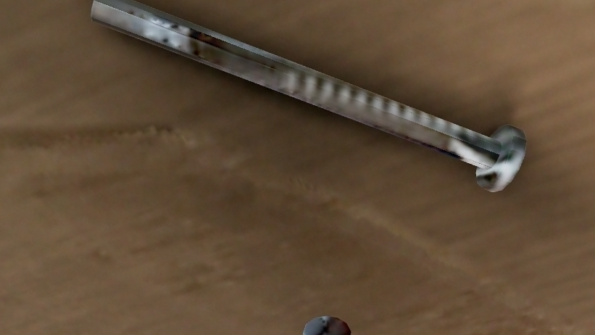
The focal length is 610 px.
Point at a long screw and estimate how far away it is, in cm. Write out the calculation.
Location: (190, 43)
Opposite edges: (95, 22), (520, 165)
Size in pixels = sqrt((520 - 95)**2 + (165 - 22)**2) = 448 px
Actual size ~ 8.0 cm
Depth = focal length * actual size / size in pixels = 610 * 8.0 / 448 = 10.9 cm
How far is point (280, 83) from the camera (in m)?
0.109
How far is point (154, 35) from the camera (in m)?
0.106
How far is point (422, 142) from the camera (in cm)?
11.4
